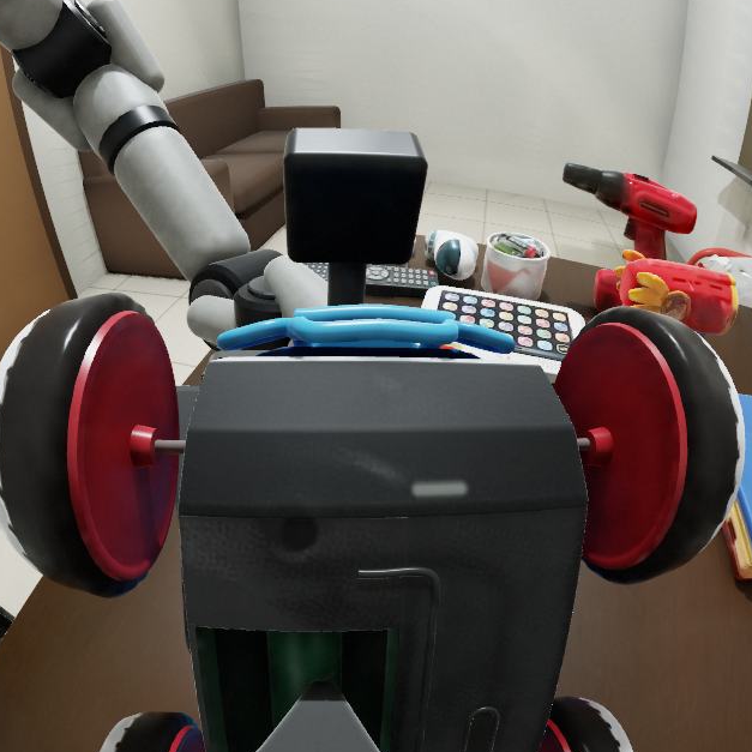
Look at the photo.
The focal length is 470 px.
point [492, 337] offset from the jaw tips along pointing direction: 1.9 cm.
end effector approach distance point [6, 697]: 13.5 cm.
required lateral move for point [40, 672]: Left.
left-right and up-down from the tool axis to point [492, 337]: Right by 3.4 cm, then up by 6.9 cm.
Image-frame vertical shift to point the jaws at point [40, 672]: Down.
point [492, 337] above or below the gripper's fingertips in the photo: Above.
